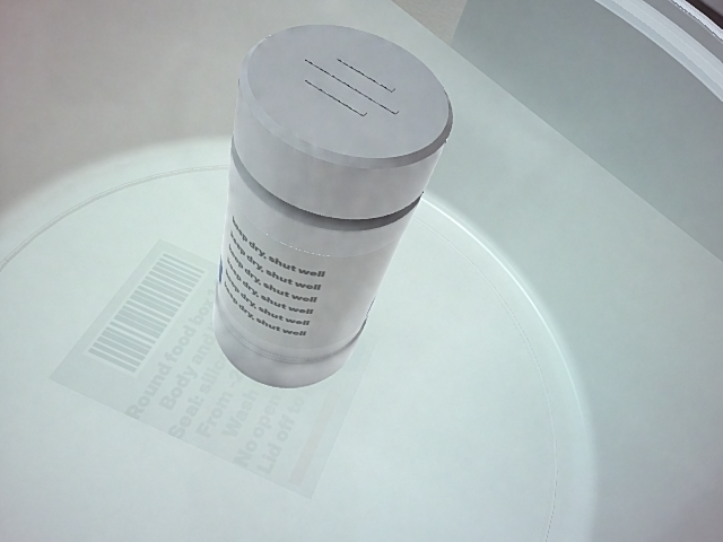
Say the depth of the point at column 328, row 330. Measure in meters. Roughly is fine. -> I'd estimate 0.12 m.
Is the separation between the point at column 397, row 226 and the camera under 0.2 m? Answer yes or no. -> yes
Tell me how far it is between the point at column 327, row 76 and the point at column 362, row 302. Measure in meters. Roughly is fine. -> approx 0.04 m
What's the z-distance of the point at column 327, row 76 from the camera? Measure in meters. Roughly is fine. -> Approximately 0.10 m.
Is the point at column 428, row 77 more than 0.22 m from where the picture was taken? Answer yes or no. -> no
For this image, determine the depth of the point at column 429, row 82. Measure in meters. Roughly is fine. -> It's about 0.10 m away.
How far from the camera would you say the point at column 362, row 302 is? Measure in meters. Roughly is fine. -> 0.12 m.
Distance from the point at column 428, row 77 to the point at column 328, row 330? Measure in meters. Roughly is fine. -> My estimate is 0.05 m.
